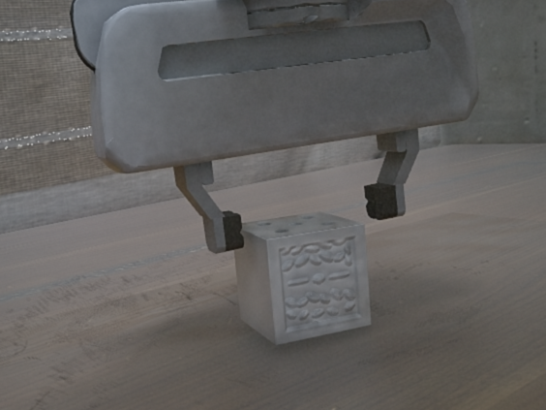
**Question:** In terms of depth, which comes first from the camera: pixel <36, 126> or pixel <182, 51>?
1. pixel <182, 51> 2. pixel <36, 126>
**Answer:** 1. pixel <182, 51>

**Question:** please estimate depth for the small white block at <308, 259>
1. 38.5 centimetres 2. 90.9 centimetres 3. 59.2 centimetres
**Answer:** 1. 38.5 centimetres

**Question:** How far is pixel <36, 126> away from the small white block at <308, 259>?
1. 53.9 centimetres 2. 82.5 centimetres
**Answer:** 1. 53.9 centimetres

